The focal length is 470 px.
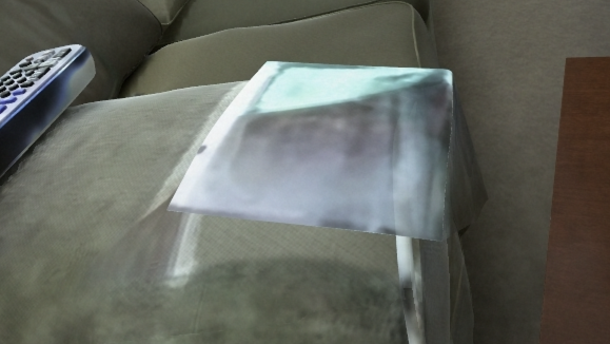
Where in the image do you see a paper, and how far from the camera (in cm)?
[291,150], 21.2 cm

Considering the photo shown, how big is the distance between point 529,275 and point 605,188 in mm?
658

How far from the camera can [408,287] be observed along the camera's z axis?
175mm

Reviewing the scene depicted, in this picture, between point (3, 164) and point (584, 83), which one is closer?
point (3, 164)

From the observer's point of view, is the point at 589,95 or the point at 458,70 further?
the point at 458,70

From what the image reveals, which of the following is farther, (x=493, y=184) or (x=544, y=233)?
(x=493, y=184)

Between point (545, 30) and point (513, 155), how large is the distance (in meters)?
0.604

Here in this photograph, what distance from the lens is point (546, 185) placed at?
103.2 cm

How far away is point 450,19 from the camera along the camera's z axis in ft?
5.604

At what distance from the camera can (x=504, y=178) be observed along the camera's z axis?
108.4 cm

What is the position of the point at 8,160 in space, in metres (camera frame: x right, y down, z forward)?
(-0.164, -0.006, 0.278)

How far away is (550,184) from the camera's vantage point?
103.1 cm

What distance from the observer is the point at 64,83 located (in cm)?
32.3

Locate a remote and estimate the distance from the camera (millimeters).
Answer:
(44,92), 307 millimeters

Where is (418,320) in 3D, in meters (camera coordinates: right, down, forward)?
(0.043, 0.056, 0.174)

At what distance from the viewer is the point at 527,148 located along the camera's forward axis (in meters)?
1.132

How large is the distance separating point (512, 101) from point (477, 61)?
0.803 feet

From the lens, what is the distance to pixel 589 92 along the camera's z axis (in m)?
0.377

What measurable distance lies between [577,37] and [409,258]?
1524 mm
